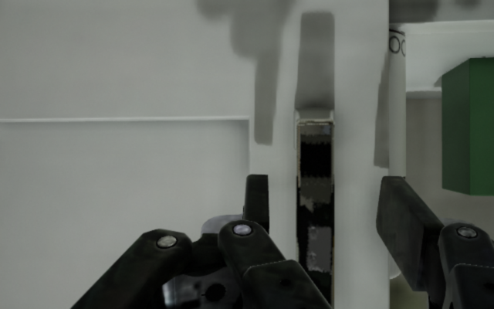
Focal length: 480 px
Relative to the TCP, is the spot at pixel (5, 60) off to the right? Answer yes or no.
no
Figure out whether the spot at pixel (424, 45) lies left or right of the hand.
That's right.
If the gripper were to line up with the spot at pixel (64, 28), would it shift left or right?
Left for the spot at pixel (64, 28).
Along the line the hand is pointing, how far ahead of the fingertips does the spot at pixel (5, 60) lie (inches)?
2.2 inches forward.
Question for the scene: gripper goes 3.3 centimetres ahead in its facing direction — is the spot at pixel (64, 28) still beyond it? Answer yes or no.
yes
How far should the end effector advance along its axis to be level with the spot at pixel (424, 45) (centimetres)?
About 9.7 centimetres.
